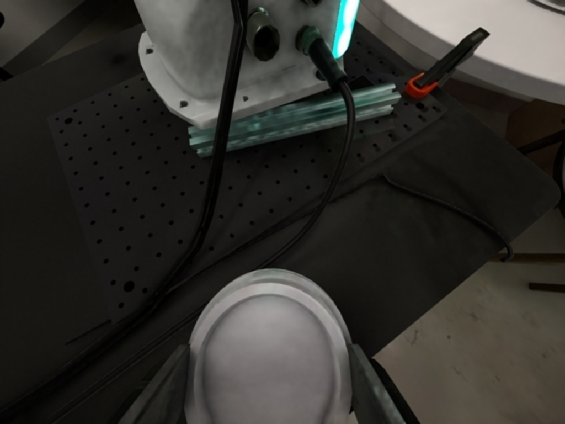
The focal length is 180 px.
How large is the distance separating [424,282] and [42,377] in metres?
0.394

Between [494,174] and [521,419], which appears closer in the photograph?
[494,174]

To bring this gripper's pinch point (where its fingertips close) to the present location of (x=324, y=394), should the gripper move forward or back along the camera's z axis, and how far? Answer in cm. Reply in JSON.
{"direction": "back", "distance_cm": 1.7}

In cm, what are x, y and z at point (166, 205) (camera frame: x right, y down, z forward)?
(-13.4, -0.7, 20.4)

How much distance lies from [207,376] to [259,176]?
17.5 cm

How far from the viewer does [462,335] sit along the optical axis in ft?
2.669

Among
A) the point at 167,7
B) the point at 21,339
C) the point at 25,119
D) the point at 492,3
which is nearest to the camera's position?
the point at 167,7

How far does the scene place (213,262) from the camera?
19.1 centimetres

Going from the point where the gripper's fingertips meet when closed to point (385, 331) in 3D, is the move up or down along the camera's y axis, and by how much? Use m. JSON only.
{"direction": "down", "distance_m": 0.043}

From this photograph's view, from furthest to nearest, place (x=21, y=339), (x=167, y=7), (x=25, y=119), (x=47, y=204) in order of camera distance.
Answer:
(x=25, y=119), (x=47, y=204), (x=21, y=339), (x=167, y=7)

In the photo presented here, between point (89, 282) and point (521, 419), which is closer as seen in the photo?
point (89, 282)

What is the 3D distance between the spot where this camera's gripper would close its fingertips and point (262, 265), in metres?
0.069

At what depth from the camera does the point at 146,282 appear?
0.181m

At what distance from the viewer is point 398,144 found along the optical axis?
0.760 feet

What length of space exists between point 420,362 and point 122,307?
1144mm

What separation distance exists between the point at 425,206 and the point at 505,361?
1.214m

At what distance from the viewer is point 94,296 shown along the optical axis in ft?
0.627

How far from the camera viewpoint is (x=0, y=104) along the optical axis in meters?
0.273

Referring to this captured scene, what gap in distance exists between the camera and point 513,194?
8.20 inches

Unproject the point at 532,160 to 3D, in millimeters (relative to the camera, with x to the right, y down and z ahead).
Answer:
(1302, -266, 915)

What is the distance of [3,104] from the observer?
0.273 meters

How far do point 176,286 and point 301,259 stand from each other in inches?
5.35

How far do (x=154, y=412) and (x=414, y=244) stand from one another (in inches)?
9.31

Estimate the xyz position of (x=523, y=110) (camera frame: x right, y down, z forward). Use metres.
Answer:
(1.484, -0.624, 1.083)

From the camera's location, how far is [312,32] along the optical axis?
135 mm

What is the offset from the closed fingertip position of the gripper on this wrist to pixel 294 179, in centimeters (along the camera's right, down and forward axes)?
(2.1, -11.4, 11.1)
